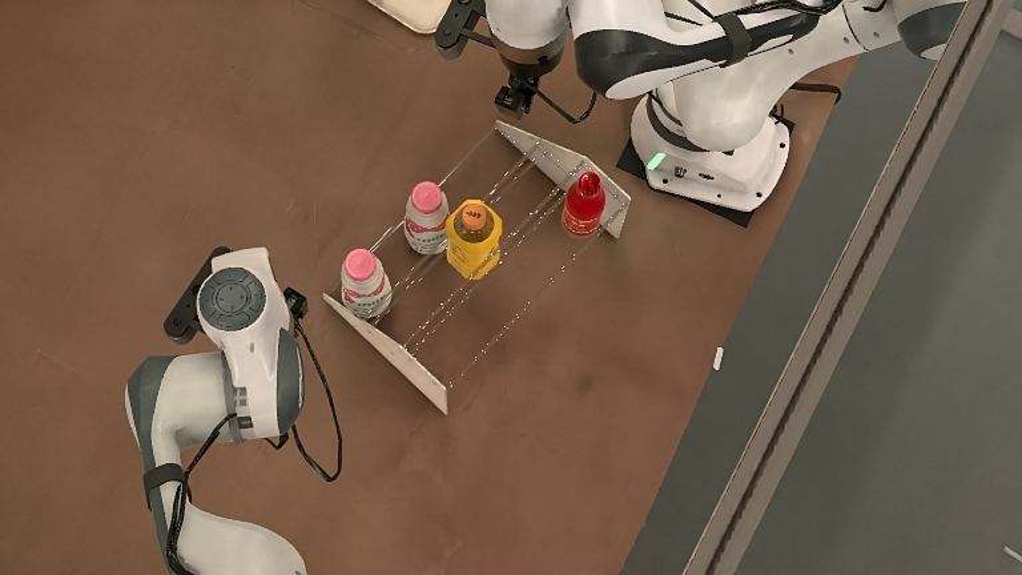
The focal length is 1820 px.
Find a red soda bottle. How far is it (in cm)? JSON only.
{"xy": [578, 218], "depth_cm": 226.7}
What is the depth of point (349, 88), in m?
2.60
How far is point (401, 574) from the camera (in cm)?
245.1
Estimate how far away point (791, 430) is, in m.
1.27
